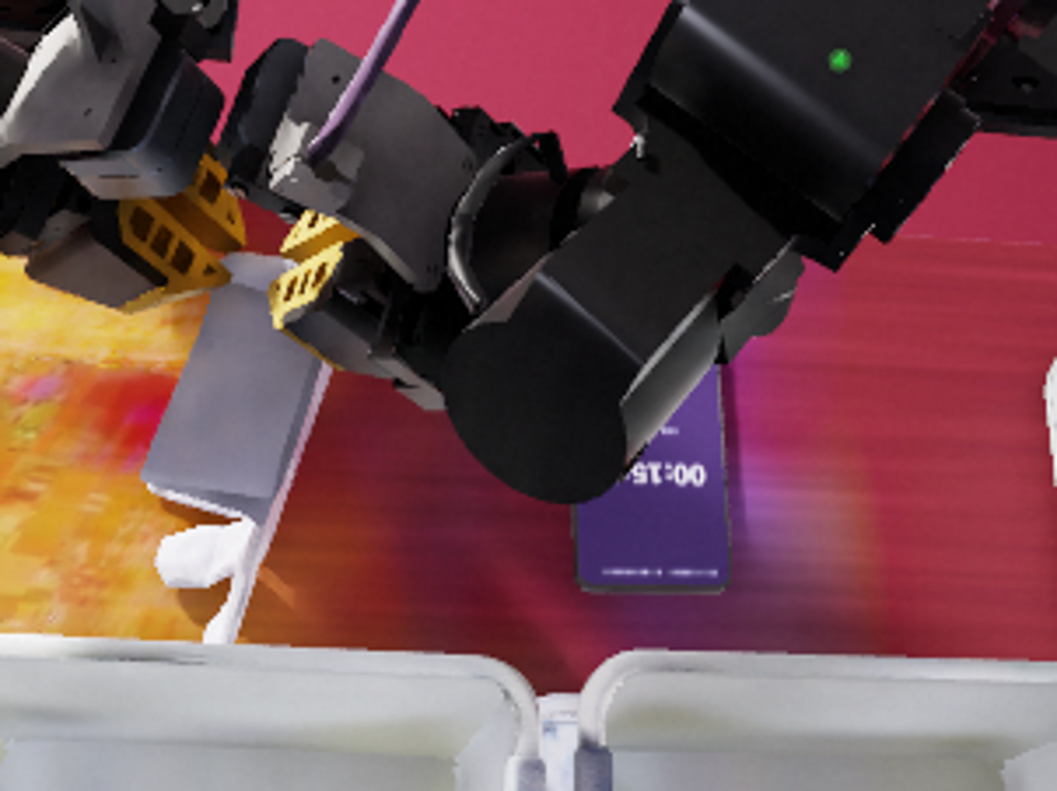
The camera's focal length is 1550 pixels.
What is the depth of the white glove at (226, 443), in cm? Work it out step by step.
Actual span ≈ 5.1 cm
Edges: (161, 420), (294, 468)
Span in the image = √((294 − 161)² + (468 − 420)²) = 141 px
Depth = focal length × actual span / span in the image = 1550 × 5.1 / 141 = 56.1 cm
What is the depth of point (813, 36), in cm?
40.1
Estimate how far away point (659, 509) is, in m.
0.722
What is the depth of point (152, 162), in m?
0.470
